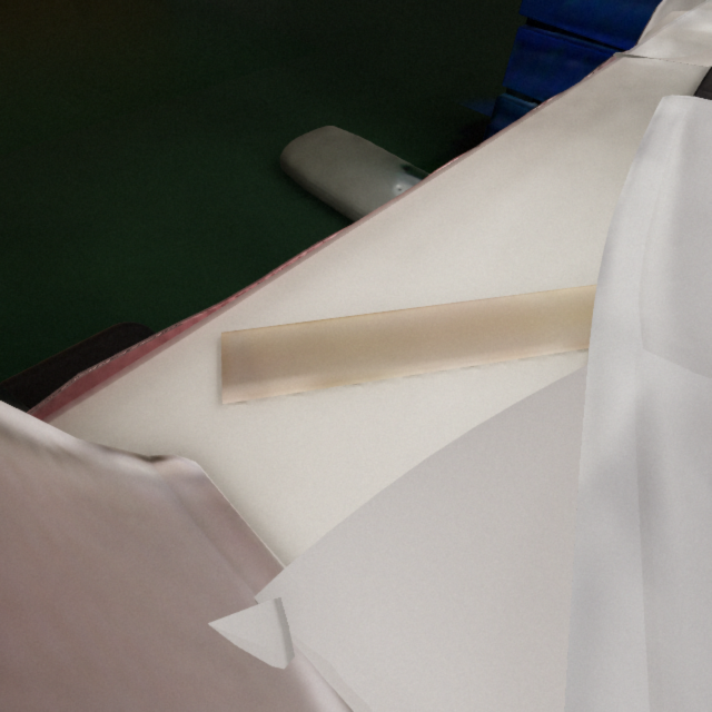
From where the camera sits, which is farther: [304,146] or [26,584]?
[304,146]

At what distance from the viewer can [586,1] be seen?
2.955ft

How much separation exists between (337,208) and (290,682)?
4.214 ft

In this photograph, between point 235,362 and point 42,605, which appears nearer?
point 42,605

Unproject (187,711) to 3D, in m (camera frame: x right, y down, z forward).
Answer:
(-0.012, 0.026, 0.030)

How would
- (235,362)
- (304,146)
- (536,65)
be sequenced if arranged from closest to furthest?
(235,362), (536,65), (304,146)

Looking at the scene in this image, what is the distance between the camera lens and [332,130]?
1388mm

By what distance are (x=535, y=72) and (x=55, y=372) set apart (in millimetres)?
1241

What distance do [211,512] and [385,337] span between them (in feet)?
0.188

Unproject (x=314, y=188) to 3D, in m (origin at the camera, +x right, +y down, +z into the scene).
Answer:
(-0.126, -0.508, 1.270)

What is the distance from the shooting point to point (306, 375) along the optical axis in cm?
9.8

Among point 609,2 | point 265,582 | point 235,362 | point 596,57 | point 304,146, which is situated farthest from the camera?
point 304,146

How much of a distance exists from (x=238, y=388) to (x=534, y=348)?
0.238 feet

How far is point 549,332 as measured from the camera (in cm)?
10.8

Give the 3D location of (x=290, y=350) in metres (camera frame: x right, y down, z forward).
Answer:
(-0.016, -0.001, 0.102)

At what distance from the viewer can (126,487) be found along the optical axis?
5.4 centimetres

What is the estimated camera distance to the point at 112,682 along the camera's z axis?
2.6cm

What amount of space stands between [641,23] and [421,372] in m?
1.163

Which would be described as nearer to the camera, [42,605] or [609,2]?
[42,605]

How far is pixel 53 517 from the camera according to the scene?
34 millimetres

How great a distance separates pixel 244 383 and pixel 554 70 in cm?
126.6

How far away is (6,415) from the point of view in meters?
0.039

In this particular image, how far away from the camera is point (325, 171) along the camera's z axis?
1245 mm
